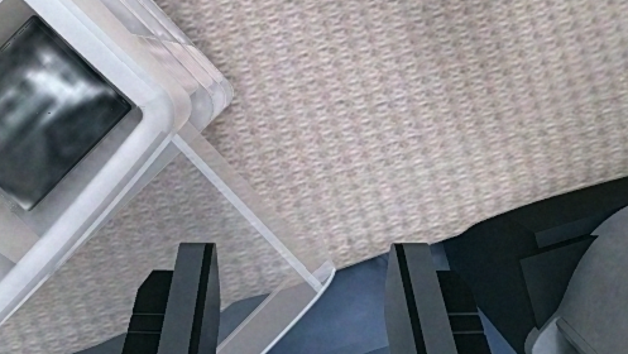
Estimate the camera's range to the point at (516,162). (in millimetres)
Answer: Estimated at 405 mm.
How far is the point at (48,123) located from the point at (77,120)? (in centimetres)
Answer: Around 0.8 cm, point to point.
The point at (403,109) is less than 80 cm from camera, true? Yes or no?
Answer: yes
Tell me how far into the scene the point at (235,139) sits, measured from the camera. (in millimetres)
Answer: Estimated at 392 mm.
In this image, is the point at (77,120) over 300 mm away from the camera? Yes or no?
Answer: no
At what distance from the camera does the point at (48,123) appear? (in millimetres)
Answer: Somewhere near 190 mm.
